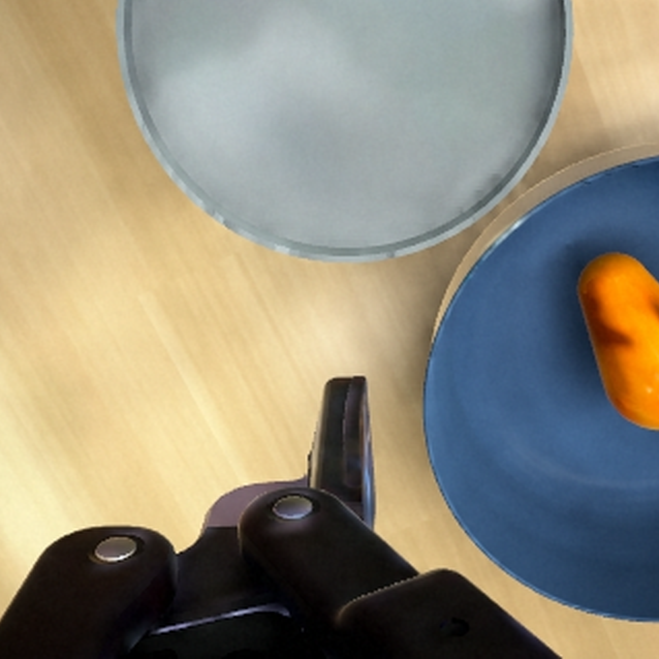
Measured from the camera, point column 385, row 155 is 18.1cm away.
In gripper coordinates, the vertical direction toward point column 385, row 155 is up.
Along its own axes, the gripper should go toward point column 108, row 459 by 11.6cm left and 7.7cm down.
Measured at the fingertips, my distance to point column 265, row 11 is 8.4cm.
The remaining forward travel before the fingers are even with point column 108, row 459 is 11.9cm.
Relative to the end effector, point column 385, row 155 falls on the left.
